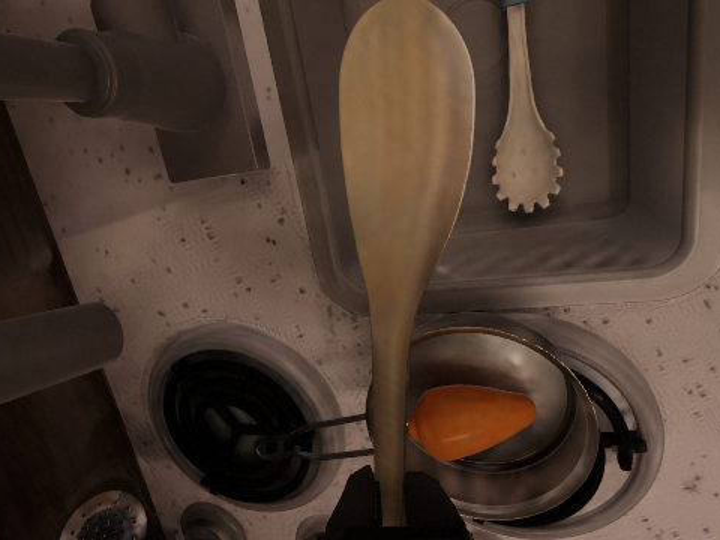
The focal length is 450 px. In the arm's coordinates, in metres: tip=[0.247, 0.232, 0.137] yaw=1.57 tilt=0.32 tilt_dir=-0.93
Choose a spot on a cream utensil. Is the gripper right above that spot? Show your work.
Cream utensil: pixel (531, 176)
Going straight down, the gripper lands at: (420, 379)
Offset right in the image ~ 0.048 m
Offset up in the image ~ 0.092 m
Image right, in the arm's axes = (cos(yaw), sin(yaw)) = (cos(1.57), sin(1.57)) = (0.001, 1.000)
Image up, in the arm's axes = (-sin(yaw), cos(yaw)) = (-1.000, 0.001)
Move = offset right * image right + offset up * image up = 0.048 * (0.001, 1.000) + 0.092 * (-1.000, 0.001) = (-0.092, 0.048) m
Target = tip + move = (0.247, 0.232) + (-0.092, 0.048) = (0.155, 0.280) m
Distance to move = sqrt((-0.092)**2 + 0.048**2) = 0.104 m
Lined up (within 0.02 m)? 0.104 >= 0.02, so no
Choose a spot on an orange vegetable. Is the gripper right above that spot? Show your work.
Orange vegetable: pixel (453, 411)
Going straight down, the gripper lands at: (420, 379)
Offset right in the image ~ 0.019 m
Offset up in the image ~ 0.004 m
Image right, in the arm's axes = (cos(yaw), sin(yaw)) = (cos(1.57), sin(1.57)) = (0.001, 1.000)
Image up, in the arm's axes = (-sin(yaw), cos(yaw)) = (-1.000, 0.001)
Move = offset right * image right + offset up * image up = 0.019 * (0.001, 1.000) + 0.004 * (-1.000, 0.001) = (-0.004, 0.019) m
Target = tip + move = (0.247, 0.232) + (-0.004, 0.019) = (0.243, 0.251) m
Distance to move = sqrt((-0.004)**2 + 0.019**2) = 0.019 m
Lined up (within 0.02 m)? 0.019 < 0.02, so yes
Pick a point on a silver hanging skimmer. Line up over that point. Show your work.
Silver hanging skimmer: pixel (114, 495)
Going straight down, the gripper lands at: (420, 379)
Offset right in the image ~ -0.194 m
Offset up in the image ~ -0.111 m
Image right, in the arm's axes = (cos(yaw), sin(yaw)) = (cos(1.57), sin(1.57)) = (0.001, 1.000)
Image up, in the arm's axes = (-sin(yaw), cos(yaw)) = (-1.000, 0.001)
Move = offset right * image right + offset up * image up = -0.194 * (0.001, 1.000) + (-0.111) * (-1.000, 0.001) = (0.111, -0.194) m
Target = tip + move = (0.247, 0.232) + (0.111, -0.194) = (0.358, 0.038) m
Distance to move = sqrt(0.111**2 + (-0.194)**2) = 0.224 m
Lined up before the move (within 0.02 m)? 0.224 >= 0.02, so no
